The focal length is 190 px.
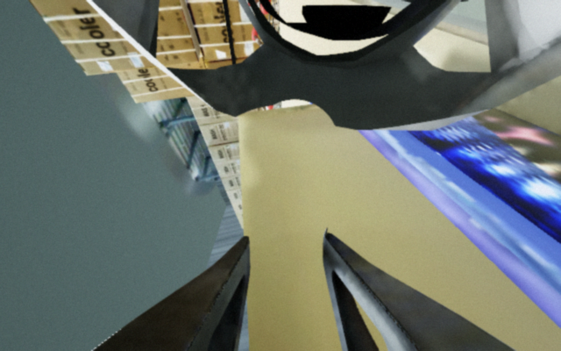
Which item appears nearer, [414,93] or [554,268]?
[414,93]

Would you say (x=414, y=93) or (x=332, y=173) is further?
(x=332, y=173)

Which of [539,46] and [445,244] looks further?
[445,244]

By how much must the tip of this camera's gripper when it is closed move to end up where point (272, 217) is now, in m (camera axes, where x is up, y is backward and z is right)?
(0.011, -0.017, -0.009)

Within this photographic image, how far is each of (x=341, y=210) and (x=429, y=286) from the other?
0.05 metres

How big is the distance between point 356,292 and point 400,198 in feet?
0.28

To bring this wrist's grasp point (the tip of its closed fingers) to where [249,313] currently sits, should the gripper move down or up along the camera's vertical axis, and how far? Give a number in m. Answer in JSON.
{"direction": "down", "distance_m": 0.026}

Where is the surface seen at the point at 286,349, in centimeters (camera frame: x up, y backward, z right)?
(-7.1, -7.7, 0.2)

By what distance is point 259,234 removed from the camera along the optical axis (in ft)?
0.37

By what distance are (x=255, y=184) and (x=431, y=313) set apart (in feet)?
0.37

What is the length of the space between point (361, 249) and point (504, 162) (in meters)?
0.11

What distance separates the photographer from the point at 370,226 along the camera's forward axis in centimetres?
11.2

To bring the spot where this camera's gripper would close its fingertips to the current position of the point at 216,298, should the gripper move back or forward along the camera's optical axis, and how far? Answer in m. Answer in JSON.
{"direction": "back", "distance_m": 0.052}

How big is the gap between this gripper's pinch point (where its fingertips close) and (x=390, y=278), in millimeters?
54

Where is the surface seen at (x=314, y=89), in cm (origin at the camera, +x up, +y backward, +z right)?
(0.7, -1.6, 0.3)

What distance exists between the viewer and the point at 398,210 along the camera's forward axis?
4.67 inches

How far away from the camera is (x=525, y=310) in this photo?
8.2cm

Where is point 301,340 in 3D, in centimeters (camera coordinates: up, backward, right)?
(-6.9, -7.9, 0.9)

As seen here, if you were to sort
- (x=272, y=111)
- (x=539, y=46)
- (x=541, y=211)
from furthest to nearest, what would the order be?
(x=272, y=111) → (x=541, y=211) → (x=539, y=46)

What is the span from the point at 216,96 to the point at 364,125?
0.01 m

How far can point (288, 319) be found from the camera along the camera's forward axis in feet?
0.27

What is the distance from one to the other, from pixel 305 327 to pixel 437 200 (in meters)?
0.09

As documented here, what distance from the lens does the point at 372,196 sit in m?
0.13

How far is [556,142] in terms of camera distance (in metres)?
0.14

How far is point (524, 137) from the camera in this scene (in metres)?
0.14

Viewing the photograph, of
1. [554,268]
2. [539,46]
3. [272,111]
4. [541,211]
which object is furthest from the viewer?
[272,111]

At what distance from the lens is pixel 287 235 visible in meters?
0.11
